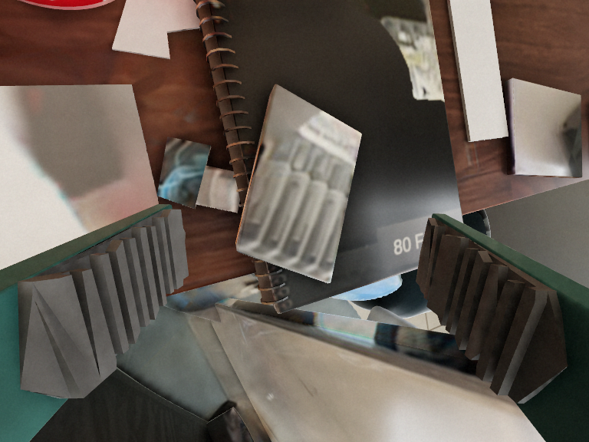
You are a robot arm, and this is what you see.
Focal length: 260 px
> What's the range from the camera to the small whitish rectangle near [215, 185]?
15.4 cm
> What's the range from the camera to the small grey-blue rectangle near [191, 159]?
15.4 cm
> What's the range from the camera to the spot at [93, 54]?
14.9 cm
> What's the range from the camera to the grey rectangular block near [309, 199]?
14.5 cm
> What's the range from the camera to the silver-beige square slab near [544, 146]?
24.3 cm
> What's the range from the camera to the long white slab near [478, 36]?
22.5 cm
